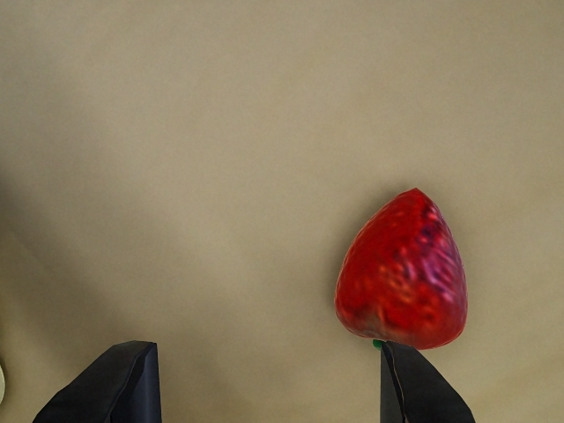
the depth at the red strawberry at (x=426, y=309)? Approximately 0.19 metres
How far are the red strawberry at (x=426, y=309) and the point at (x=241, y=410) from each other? Approximately 0.09 metres
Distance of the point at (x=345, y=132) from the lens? Approximately 0.22 metres
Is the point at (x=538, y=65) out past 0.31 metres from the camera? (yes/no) No
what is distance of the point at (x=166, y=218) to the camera Approximately 0.23 metres
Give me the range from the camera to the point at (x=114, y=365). Approximately 0.15 metres
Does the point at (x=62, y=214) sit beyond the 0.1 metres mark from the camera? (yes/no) Yes
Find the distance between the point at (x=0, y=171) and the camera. Approximately 0.22 metres
